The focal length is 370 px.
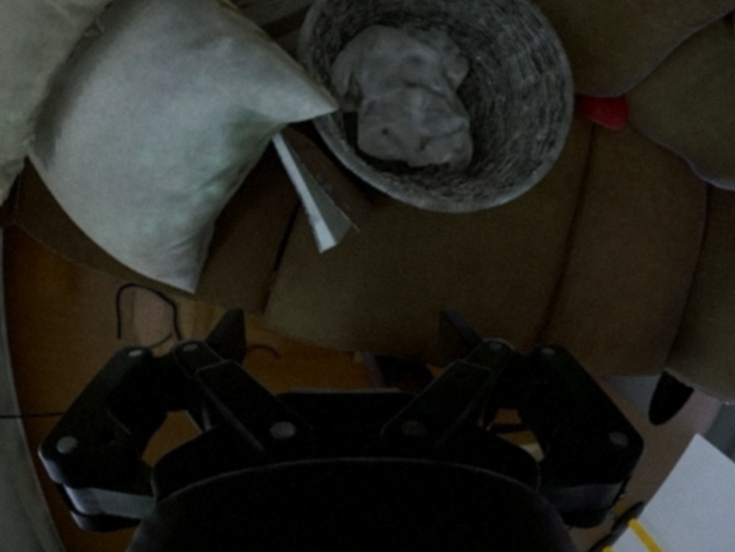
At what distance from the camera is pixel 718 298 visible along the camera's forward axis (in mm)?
715

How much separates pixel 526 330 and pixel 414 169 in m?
0.403

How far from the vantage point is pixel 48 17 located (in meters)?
0.149

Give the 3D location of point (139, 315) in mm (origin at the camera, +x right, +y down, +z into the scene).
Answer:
(-714, 129, 1018)

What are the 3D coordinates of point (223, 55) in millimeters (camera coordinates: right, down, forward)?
(-109, -171, 239)

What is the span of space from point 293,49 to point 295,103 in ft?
0.703

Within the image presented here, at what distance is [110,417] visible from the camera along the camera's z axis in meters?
0.069

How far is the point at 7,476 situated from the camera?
88.3 cm

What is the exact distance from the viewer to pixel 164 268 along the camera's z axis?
479 millimetres

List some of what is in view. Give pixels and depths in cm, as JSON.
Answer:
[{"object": "crumpled cloth", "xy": [376, 62], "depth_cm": 39.6}, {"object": "grey wicker basket", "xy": [488, 187], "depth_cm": 37.4}, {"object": "white book", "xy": [313, 201], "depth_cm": 36.6}]

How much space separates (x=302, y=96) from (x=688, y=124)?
0.764m

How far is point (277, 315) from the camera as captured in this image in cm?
62.4

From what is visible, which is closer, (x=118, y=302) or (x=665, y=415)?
(x=118, y=302)

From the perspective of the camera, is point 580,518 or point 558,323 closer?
point 580,518

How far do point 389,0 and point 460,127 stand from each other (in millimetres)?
177

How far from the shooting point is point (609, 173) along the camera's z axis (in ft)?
2.198

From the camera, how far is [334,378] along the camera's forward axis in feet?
3.889

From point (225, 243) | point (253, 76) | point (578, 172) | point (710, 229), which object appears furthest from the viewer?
point (710, 229)
